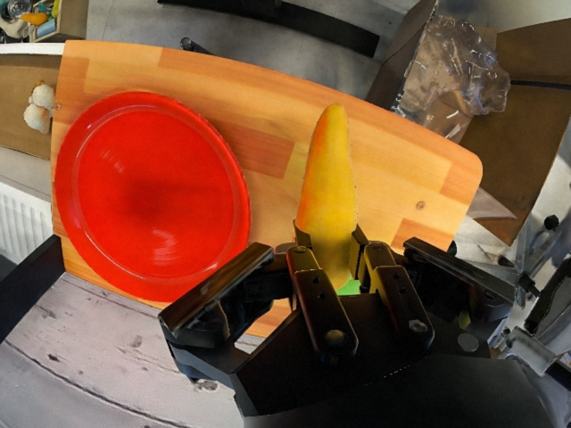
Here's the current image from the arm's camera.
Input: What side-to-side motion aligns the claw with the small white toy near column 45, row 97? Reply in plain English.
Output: 12in to the left to line up with the small white toy near column 45, row 97.
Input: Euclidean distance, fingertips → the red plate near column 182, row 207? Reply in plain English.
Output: 5in away.
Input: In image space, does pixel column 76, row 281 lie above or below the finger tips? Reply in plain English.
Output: Pixel column 76, row 281 appears below the finger tips in the image.
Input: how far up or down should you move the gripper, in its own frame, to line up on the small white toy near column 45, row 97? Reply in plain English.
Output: Just 5in up.
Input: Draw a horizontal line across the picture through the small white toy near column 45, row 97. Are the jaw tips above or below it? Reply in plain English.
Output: In the picture, the jaw tips are below the small white toy near column 45, row 97.
